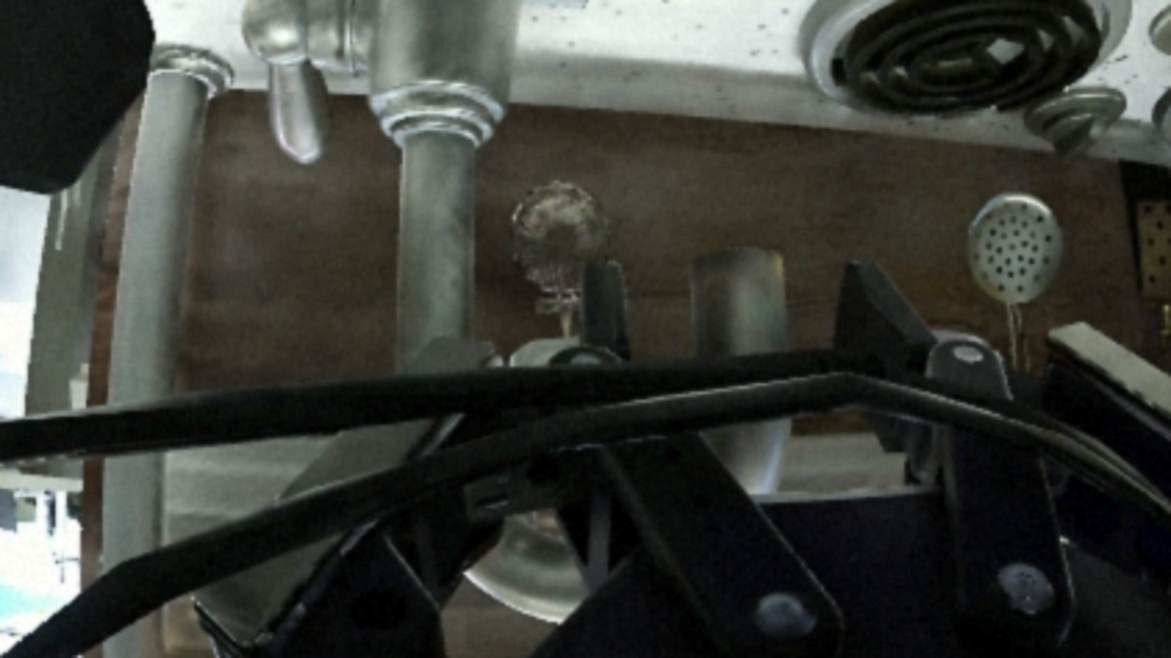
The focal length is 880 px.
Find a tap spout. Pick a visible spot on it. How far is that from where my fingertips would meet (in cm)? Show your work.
Where the fingertips would meet: at (729, 297), depth ≈ 17.5 cm
Tap spout: at (428, 251), depth ≈ 21.2 cm
Forward = object depth - fingertip depth = 21.2 - 17.5 = 3.7 cm
Right of the fingertips ≈ -6.8 cm
Down from the fingertips ≈ -0.8 cm
Total distance = √(forward² + right² + down²) = √(3.7² + (-6.8)² + (-0.8)²) = 7.8 cm
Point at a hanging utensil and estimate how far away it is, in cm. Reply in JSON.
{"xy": [1014, 209], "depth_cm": 34.1}
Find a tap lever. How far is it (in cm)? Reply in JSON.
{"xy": [284, 31], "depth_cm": 22.2}
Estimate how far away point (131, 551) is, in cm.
26.9
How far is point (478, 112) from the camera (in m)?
0.221
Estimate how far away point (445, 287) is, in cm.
21.1
